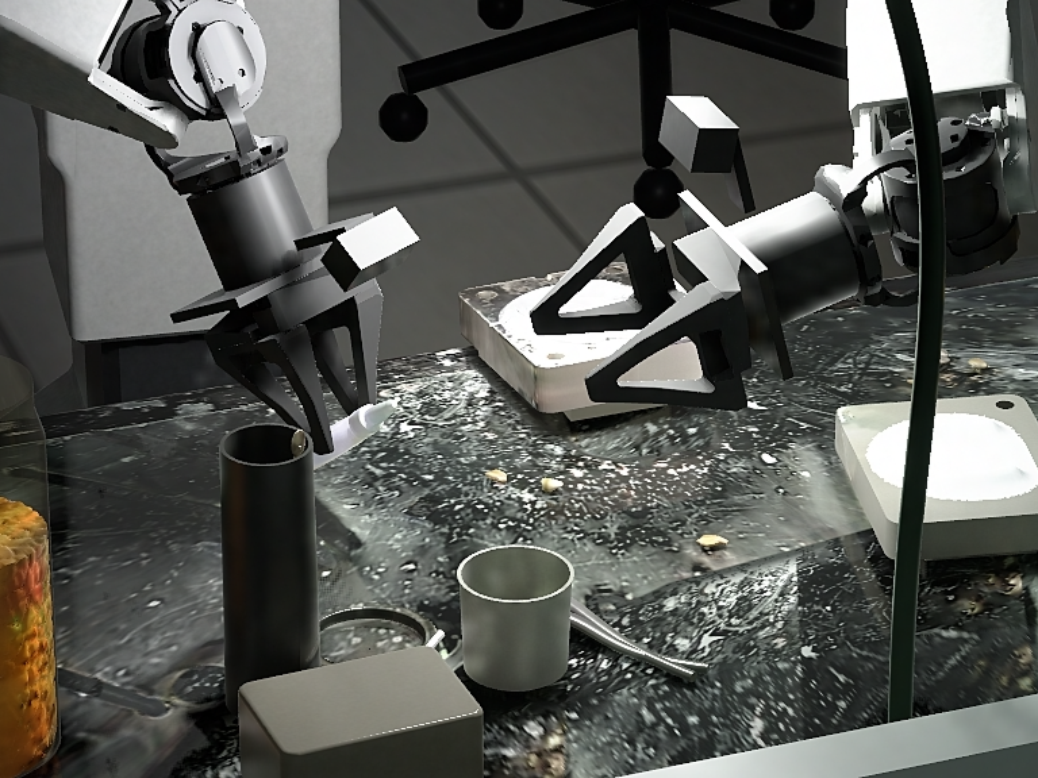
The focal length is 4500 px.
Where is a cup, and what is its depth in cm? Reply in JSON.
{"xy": [498, 599], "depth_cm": 227.9}
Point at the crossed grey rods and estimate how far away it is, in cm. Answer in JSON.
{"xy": [679, 666], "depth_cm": 232.0}
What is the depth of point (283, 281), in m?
2.38
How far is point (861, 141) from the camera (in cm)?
232.9
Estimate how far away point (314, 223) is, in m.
2.82
